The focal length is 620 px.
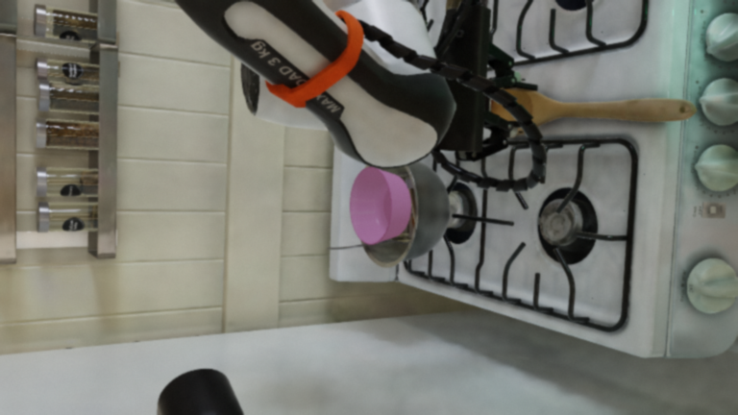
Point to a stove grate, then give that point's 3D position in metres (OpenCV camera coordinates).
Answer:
(570, 317), at (0.245, 0.134, 0.754)

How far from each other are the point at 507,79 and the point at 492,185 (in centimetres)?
19.6

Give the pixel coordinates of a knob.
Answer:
(719, 281)

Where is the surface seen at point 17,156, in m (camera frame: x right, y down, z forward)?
(-0.514, -0.075, 0.909)

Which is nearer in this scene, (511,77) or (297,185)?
(511,77)

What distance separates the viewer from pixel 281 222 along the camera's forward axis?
111.5cm

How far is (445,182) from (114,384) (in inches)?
23.07

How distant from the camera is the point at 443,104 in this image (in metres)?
0.468

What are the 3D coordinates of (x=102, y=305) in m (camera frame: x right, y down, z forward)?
(-0.422, 0.156, 0.983)

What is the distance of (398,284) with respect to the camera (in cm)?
128.4

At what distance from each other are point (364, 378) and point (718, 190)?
0.486 m

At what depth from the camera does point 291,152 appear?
3.737 feet

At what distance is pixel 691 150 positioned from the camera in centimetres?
68.5

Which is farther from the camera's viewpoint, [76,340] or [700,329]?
[76,340]

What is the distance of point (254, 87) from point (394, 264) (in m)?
0.444

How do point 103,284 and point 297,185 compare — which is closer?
point 103,284

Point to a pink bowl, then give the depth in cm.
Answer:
(369,203), 101.0 cm

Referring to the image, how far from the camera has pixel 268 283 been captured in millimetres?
1110

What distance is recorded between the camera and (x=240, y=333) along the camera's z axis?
3.357 ft

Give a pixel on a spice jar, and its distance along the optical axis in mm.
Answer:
(86,140), 915 mm

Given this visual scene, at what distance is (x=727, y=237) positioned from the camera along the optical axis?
2.291 feet
